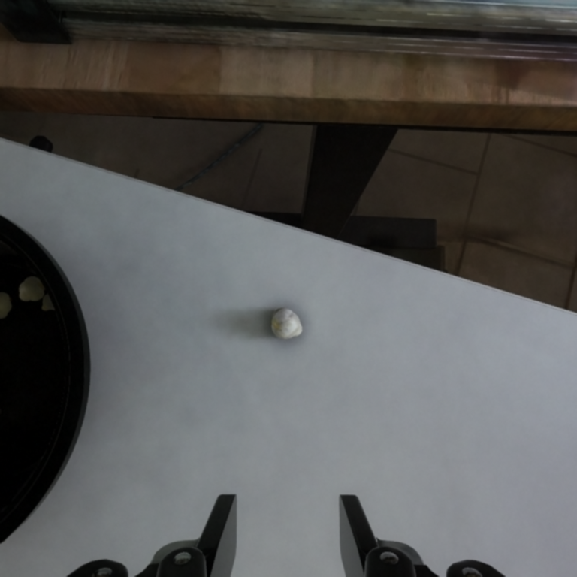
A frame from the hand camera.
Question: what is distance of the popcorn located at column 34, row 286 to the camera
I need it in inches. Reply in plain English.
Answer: Estimated at 8.3 inches.

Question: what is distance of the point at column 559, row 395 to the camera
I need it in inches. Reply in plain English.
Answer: Estimated at 8.6 inches.

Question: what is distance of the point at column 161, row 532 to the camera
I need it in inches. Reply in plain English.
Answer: Estimated at 8.2 inches.

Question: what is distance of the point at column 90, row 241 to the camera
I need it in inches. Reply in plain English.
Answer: Estimated at 9.0 inches.

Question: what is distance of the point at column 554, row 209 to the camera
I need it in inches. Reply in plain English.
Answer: Estimated at 39.9 inches.

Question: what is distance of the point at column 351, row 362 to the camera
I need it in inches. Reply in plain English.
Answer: Estimated at 8.7 inches.

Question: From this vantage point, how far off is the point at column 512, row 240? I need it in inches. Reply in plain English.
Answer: Looks like 39.5 inches.

